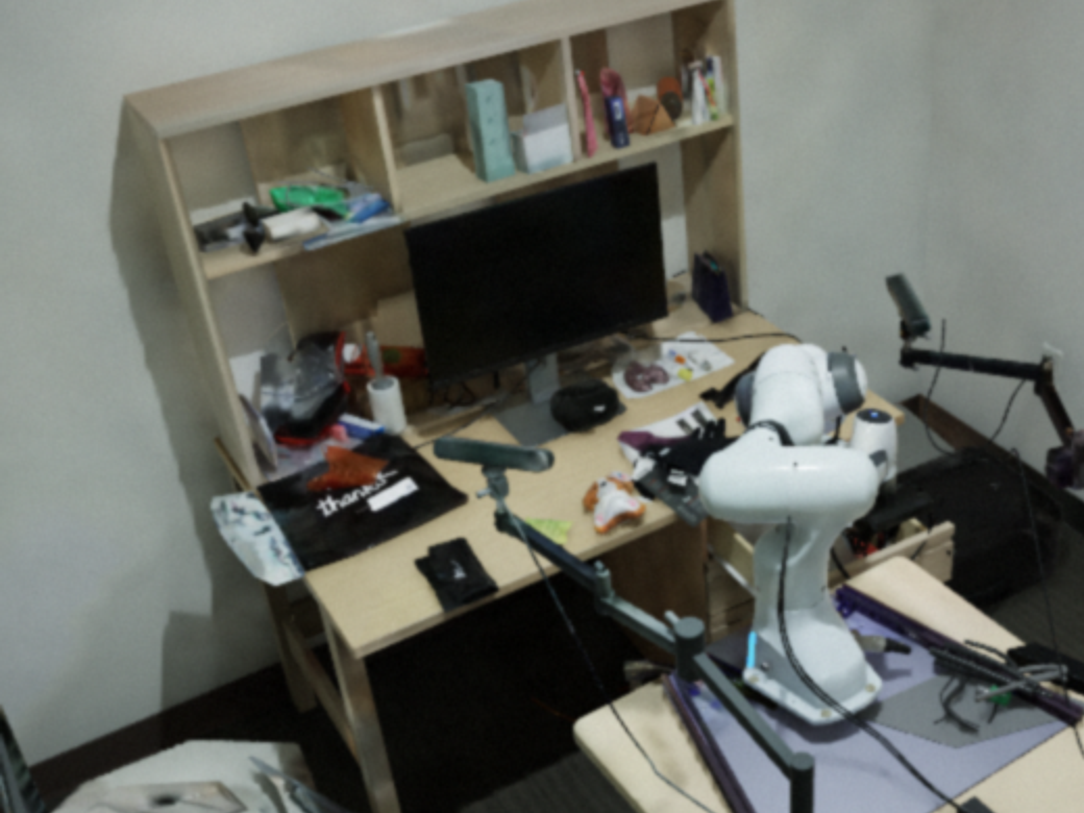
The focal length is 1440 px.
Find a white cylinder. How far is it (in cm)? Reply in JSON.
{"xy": [376, 388], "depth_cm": 295.7}
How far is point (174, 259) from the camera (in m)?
2.792
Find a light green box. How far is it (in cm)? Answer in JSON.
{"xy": [495, 161], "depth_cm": 289.2}
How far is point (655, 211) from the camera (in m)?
2.933
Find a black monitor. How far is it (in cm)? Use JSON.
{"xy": [497, 288], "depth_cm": 283.5}
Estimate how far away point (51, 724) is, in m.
3.192
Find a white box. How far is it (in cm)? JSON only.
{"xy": [549, 140], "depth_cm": 291.6}
